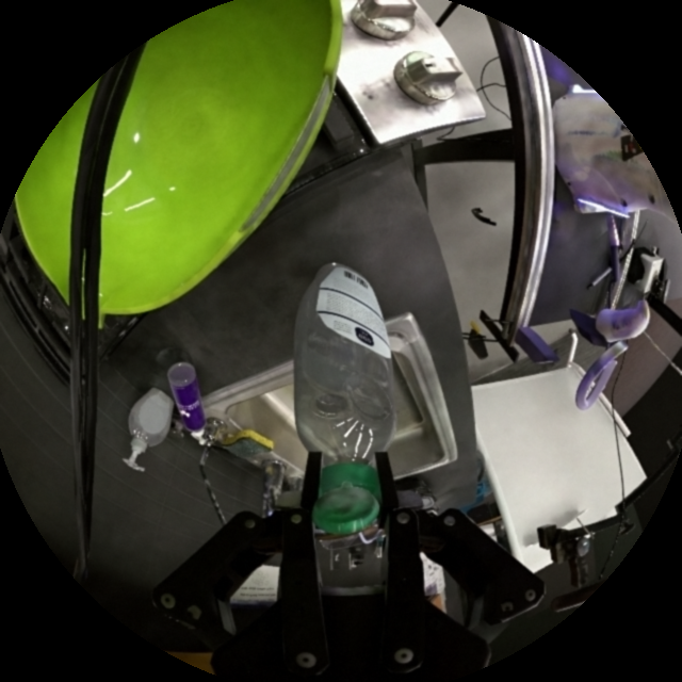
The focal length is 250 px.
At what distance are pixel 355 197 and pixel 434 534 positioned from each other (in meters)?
0.27

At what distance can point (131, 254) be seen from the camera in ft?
0.35

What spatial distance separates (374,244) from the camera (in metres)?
0.26

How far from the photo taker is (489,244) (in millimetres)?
1065

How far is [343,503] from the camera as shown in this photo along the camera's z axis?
82 mm

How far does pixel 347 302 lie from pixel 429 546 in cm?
17.6

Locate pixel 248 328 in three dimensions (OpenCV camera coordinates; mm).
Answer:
(-125, -17, 318)

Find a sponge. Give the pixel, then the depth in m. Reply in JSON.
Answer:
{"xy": [253, 440], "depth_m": 0.440}

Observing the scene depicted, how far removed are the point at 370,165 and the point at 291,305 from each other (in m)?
0.19

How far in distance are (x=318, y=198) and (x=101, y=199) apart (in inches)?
8.94

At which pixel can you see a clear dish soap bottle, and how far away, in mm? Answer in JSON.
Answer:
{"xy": [327, 370], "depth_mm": 138}

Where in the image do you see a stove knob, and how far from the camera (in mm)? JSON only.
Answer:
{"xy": [427, 76], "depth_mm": 86}

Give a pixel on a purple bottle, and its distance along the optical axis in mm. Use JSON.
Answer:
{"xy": [184, 394], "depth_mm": 330}

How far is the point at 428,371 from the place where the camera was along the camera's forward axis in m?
0.37

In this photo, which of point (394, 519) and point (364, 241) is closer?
point (394, 519)

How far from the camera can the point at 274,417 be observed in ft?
1.95

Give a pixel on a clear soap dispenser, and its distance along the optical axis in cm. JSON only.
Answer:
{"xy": [156, 419], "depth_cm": 35.4}

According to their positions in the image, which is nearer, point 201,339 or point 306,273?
point 306,273

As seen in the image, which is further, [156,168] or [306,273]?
[306,273]

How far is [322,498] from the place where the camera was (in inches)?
3.45

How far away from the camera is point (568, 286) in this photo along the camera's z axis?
0.27 meters

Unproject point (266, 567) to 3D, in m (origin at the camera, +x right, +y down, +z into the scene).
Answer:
(-0.204, 0.624, 0.453)
